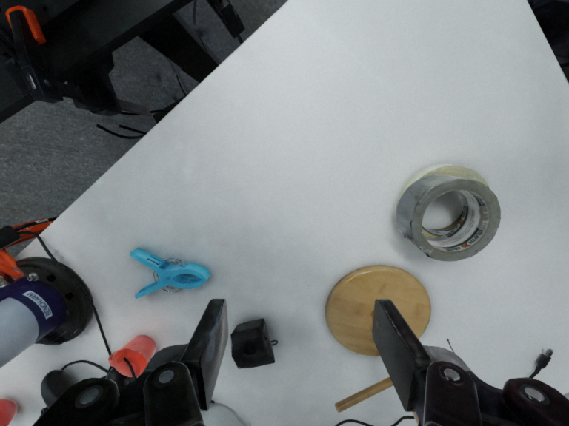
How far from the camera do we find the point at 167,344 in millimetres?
457

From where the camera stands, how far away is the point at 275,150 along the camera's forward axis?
0.365 meters

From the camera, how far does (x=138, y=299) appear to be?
437mm

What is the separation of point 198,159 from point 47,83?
189mm

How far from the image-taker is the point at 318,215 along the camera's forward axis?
0.386 m

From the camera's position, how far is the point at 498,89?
1.092 ft

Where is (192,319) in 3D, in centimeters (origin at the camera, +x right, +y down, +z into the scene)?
(-15.8, 18.2, 44.2)

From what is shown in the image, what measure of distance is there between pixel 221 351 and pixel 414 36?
400 mm

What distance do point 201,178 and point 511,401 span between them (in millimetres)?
374

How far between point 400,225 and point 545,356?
353 millimetres

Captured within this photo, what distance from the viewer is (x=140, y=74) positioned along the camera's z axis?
1.031m

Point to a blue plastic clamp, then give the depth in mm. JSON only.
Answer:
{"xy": [165, 275], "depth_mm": 397}

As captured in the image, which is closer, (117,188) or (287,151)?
(287,151)

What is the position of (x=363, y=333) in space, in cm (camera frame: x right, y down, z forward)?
(12.8, 19.6, 41.8)

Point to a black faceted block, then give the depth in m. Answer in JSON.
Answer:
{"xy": [249, 353], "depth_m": 0.393}

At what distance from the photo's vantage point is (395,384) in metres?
0.097

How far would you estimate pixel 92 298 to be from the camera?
440mm

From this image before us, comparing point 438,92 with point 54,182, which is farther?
point 54,182

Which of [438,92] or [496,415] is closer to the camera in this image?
[496,415]
